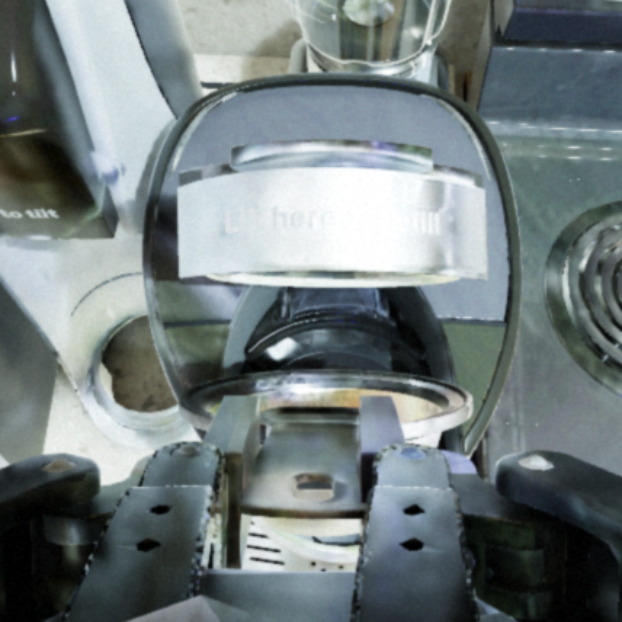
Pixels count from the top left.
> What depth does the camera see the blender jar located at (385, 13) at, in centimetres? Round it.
It's about 48 centimetres away.
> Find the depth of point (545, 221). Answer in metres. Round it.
About 0.61 metres from the camera.
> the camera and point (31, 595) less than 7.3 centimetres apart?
no
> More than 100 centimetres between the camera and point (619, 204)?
no
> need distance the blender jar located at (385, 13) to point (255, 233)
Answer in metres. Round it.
Just about 0.35 metres.
